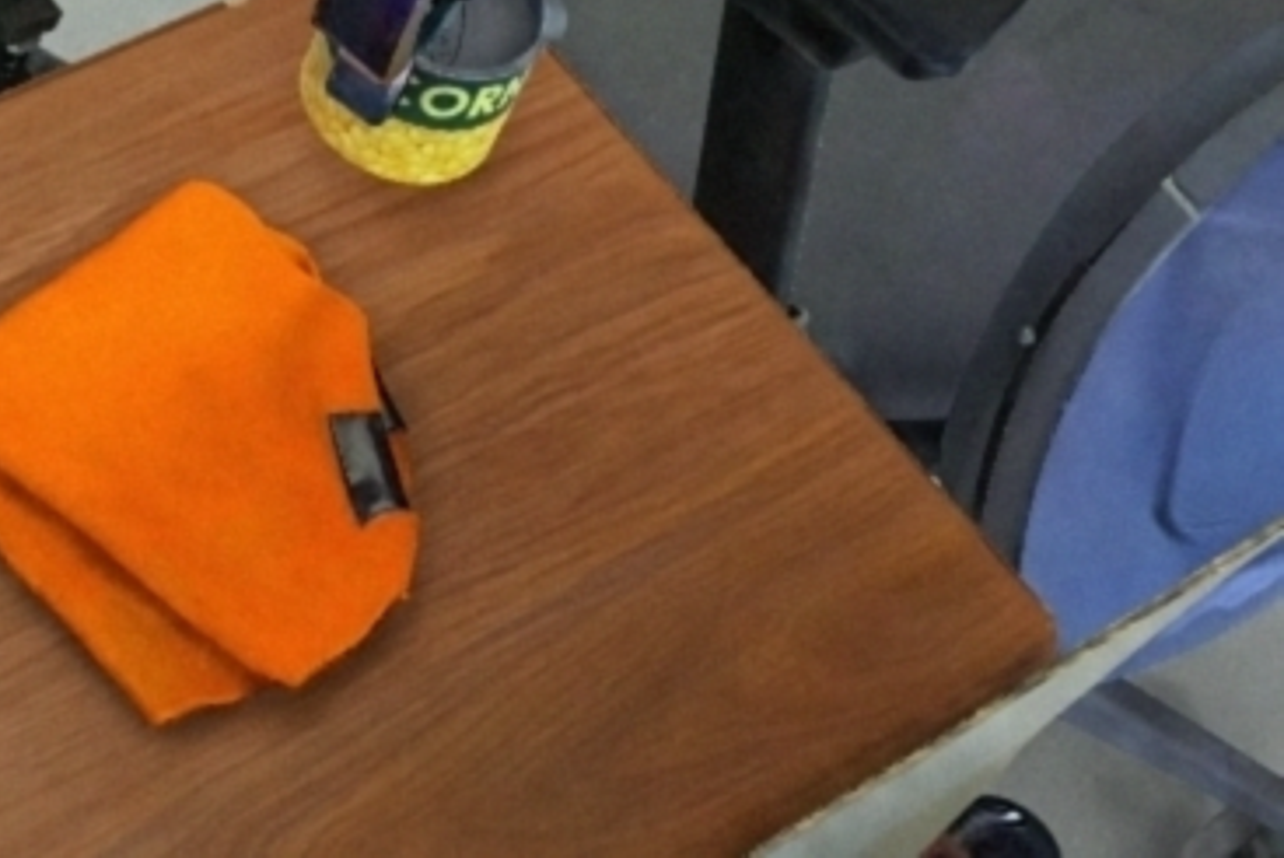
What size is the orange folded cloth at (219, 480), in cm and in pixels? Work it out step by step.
True span ≈ 15.6 cm
Edges: (54, 280), (355, 644)
Span in the image = sqrt((355 - 54)^2 + (644 - 280)^2) = 472 px
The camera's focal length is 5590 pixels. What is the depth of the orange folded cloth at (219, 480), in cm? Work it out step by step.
Distance from the camera = focal length * true span / span in the image = 5590 * 15.6 / 472 = 184.8 cm
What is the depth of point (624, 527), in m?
1.811
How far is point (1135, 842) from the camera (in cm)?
276.2
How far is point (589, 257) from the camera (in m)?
1.889
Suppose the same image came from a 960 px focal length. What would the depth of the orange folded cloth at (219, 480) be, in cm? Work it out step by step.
Distance from the camera = focal length * true span / span in the image = 960 * 15.6 / 472 = 31.7 cm
